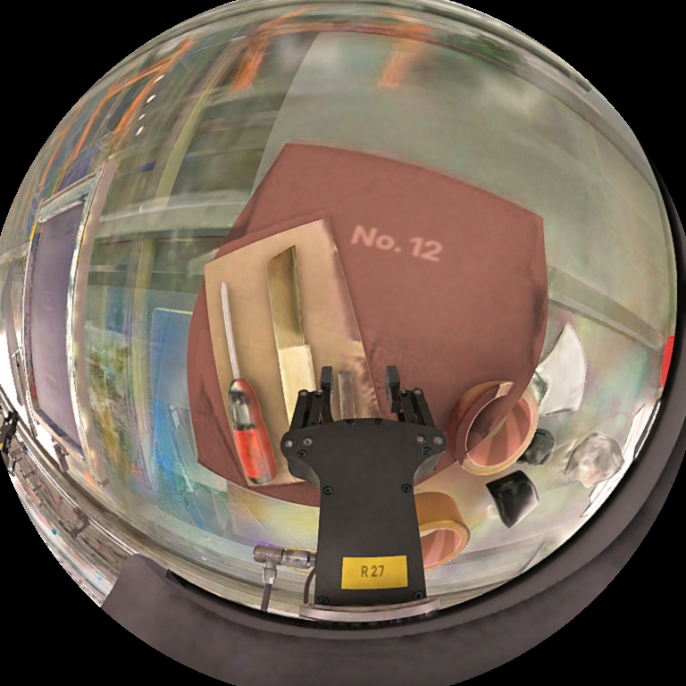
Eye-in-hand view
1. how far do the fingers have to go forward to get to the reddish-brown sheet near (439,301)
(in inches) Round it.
about 3 inches
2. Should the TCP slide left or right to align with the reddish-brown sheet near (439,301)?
right
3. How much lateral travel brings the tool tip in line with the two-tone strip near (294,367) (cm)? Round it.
6 centimetres to the left
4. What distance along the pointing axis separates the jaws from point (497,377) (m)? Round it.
about 0.01 metres
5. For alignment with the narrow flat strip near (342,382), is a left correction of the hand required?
yes
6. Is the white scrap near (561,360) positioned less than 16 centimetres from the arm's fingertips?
no
